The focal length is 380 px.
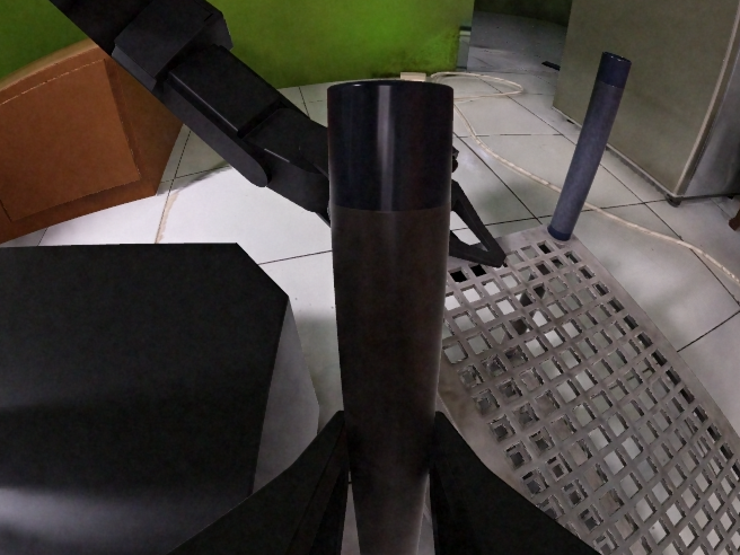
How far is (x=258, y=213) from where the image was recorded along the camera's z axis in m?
0.77

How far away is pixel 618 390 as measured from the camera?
0.47m

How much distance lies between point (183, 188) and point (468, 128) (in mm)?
822

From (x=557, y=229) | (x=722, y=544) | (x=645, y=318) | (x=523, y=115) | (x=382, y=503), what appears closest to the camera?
(x=382, y=503)

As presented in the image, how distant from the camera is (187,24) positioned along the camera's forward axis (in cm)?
27.9

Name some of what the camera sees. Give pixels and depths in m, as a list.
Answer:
- pole [390,292]: 0.069 m

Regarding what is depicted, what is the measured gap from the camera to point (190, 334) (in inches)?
10.27

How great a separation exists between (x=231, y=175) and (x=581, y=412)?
2.927ft

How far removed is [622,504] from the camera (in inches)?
6.51

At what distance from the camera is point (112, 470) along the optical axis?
18.3 cm

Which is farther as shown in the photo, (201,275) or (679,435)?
(201,275)

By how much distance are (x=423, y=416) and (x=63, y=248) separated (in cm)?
44.6

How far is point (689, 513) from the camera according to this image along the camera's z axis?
5.83 inches

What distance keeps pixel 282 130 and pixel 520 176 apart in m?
0.73

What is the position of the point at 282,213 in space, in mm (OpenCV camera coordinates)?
(-182, -132, 764)

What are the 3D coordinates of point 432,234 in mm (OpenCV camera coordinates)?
(11, -8, 67)

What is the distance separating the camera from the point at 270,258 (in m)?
0.67

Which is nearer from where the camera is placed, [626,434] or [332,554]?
[332,554]
